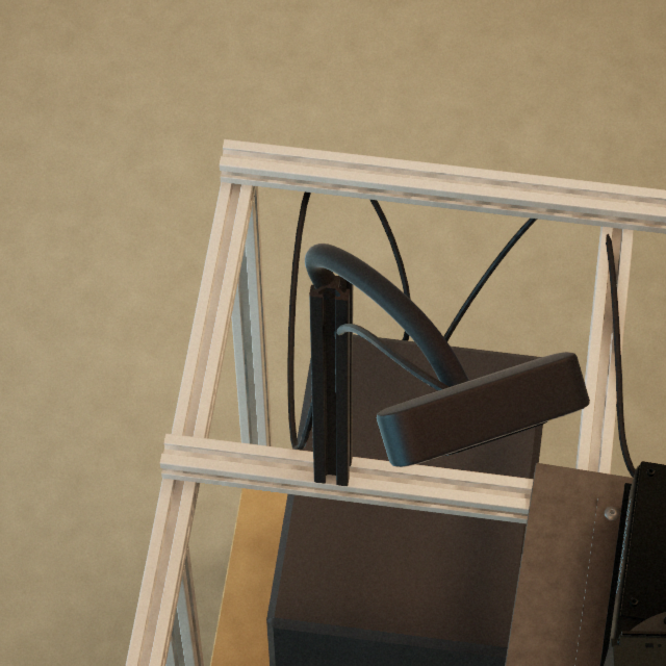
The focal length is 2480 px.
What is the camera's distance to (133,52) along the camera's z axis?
2330mm

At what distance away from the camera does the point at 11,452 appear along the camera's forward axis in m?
2.118

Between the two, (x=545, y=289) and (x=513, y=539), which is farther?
(x=545, y=289)

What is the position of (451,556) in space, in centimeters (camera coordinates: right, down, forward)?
(7.6, 14.3, 159.2)

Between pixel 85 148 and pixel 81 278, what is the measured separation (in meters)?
0.140

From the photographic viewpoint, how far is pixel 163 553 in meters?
1.438

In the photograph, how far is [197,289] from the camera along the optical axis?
219.9 centimetres

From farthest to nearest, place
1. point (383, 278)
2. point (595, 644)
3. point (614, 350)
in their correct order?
1. point (614, 350)
2. point (595, 644)
3. point (383, 278)

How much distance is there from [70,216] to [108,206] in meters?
0.036

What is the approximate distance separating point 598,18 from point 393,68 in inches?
7.99

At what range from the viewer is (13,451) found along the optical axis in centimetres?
211.9

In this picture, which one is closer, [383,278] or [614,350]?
[383,278]

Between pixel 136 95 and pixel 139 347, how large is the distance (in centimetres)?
27.0

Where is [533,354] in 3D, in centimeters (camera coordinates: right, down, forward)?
(17.5, 1.9, 216.4)

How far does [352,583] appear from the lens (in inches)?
62.30

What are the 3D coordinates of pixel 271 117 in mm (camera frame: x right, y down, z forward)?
(-57, -199, 2292)

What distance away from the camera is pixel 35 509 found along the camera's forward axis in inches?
82.32

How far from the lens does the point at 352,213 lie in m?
2.238

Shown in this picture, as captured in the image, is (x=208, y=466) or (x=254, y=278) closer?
(x=208, y=466)

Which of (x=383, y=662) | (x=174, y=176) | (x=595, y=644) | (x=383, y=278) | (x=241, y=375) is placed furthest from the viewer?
(x=174, y=176)

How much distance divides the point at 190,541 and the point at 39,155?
41.8cm

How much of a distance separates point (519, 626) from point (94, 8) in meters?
1.134

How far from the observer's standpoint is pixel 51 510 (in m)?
2.090
